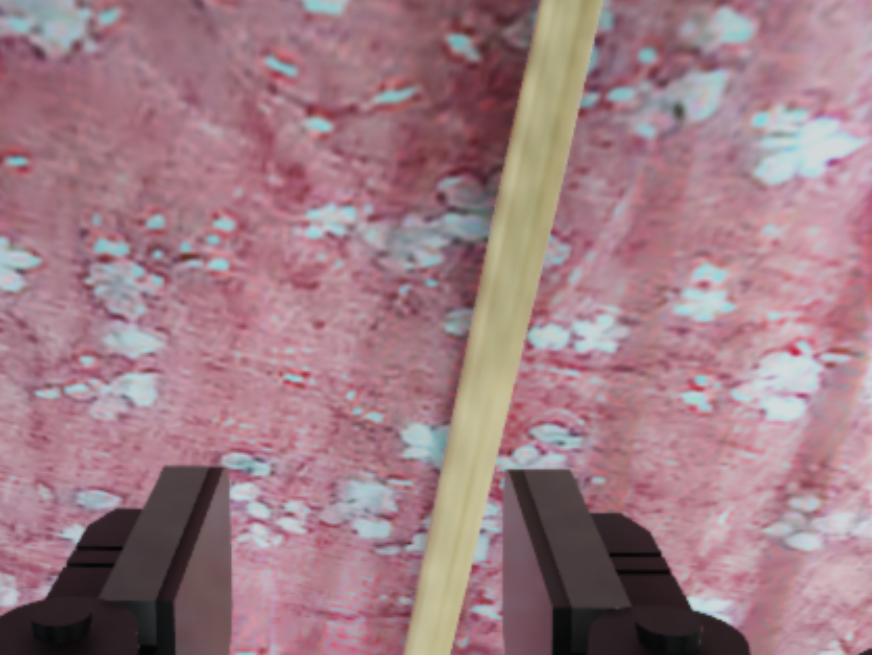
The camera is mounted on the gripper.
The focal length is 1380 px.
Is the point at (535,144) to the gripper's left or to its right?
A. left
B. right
B
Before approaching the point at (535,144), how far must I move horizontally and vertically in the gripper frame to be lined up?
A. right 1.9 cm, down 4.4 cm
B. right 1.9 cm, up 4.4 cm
B
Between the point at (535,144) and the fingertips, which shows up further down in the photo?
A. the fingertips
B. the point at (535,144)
A
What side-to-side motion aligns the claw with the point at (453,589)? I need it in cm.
Right 1.3 cm
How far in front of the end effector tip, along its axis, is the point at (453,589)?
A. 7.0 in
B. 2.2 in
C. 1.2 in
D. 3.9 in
B
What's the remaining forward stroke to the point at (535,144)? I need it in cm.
1.8 cm
